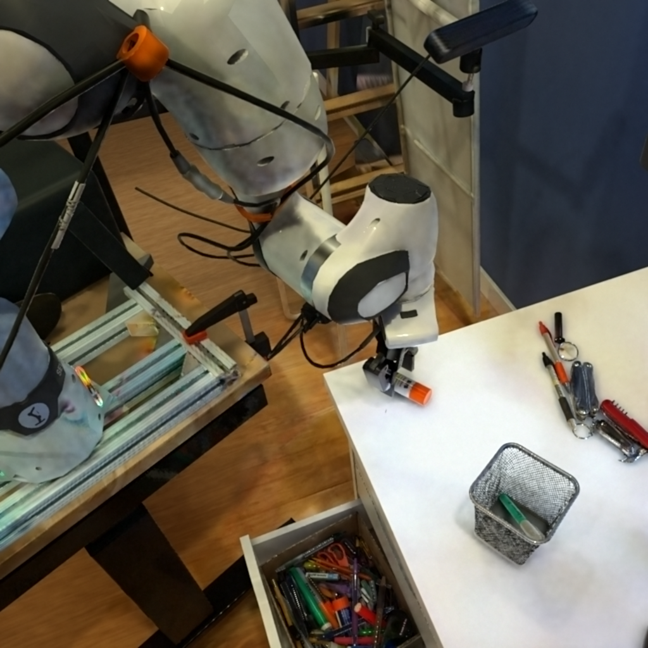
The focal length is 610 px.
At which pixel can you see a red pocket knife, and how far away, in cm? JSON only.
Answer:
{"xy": [623, 419], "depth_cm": 84.4}

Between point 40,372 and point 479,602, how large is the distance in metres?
0.58

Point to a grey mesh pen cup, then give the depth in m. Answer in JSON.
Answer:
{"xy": [505, 547], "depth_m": 0.719}

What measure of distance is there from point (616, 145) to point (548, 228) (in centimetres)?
34.7

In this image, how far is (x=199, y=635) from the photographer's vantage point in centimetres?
126.6

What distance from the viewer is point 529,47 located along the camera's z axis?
4.677 feet

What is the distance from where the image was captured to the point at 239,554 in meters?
1.53

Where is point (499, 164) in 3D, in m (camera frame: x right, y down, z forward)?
(0.497, -0.452, 1.716)

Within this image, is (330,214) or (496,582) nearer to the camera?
(496,582)

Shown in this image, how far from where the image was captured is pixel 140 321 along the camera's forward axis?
0.97 meters

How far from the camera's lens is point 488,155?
69.29 inches

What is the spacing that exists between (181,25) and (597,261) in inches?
50.92

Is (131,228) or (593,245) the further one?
(131,228)

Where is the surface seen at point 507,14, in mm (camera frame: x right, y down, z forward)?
(228, -385, 756)

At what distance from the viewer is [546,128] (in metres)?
1.46

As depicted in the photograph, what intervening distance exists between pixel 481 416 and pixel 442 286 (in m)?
1.26

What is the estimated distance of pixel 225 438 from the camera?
176.4 centimetres

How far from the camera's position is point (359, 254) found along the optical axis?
0.63m
